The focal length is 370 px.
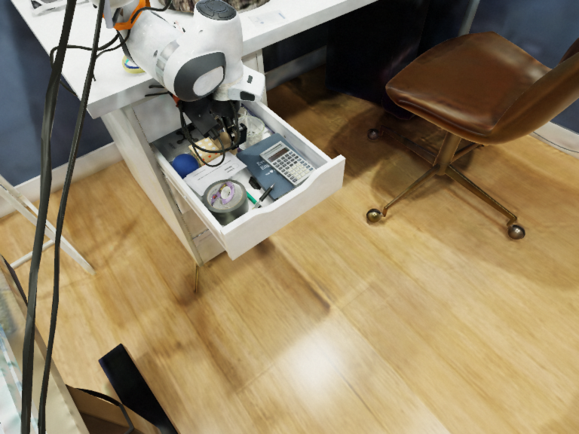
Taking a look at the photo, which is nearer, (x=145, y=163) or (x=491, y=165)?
(x=145, y=163)

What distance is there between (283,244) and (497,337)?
767 millimetres

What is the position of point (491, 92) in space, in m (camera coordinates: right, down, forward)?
(0.641, -0.395, 1.160)

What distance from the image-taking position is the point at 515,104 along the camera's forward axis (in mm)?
903

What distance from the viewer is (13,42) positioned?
3.907 ft

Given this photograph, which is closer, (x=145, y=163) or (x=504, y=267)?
(x=145, y=163)

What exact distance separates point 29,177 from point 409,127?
5.529 ft

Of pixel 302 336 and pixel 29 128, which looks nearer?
pixel 302 336

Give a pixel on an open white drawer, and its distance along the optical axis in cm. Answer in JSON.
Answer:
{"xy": [291, 206], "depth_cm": 80.6}

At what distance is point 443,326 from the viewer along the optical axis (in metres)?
1.180

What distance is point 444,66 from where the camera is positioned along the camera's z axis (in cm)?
123.1

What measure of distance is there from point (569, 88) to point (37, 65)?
5.228 feet

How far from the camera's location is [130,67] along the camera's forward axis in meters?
0.765

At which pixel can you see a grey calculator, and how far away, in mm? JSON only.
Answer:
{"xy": [278, 159], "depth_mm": 899}

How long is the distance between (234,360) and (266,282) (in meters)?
0.279

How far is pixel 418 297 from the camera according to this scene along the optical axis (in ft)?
4.079

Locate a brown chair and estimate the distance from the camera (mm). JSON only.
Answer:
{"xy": [465, 96], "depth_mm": 1140}

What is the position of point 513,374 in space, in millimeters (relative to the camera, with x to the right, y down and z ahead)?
(667, 467, 1088)

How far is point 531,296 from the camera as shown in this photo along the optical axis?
1.231 metres

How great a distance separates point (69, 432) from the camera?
382 mm
